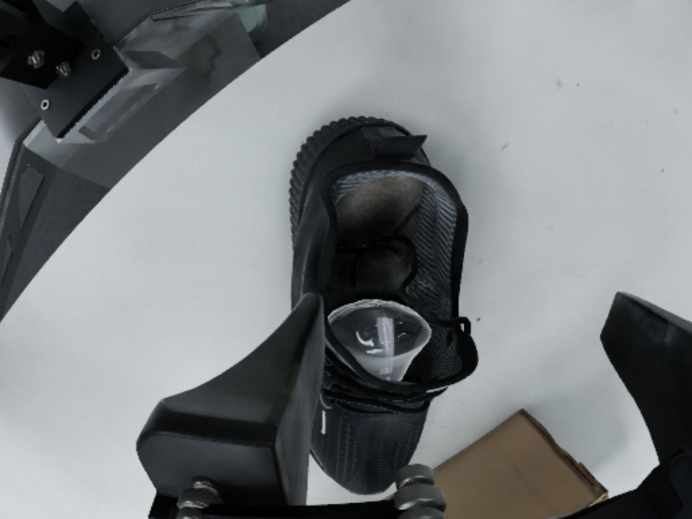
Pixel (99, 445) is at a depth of twenty-seven centimetres.
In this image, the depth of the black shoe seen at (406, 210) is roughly twenty-two centimetres.
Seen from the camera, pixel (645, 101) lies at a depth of twenty-seven centimetres.
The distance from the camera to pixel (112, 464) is twenty-seven centimetres.
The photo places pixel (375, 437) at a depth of twenty-five centimetres.
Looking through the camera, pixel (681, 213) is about thirty-one centimetres away.
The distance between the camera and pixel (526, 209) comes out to twenty-seven centimetres.
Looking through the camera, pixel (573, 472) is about twenty-three centimetres away.
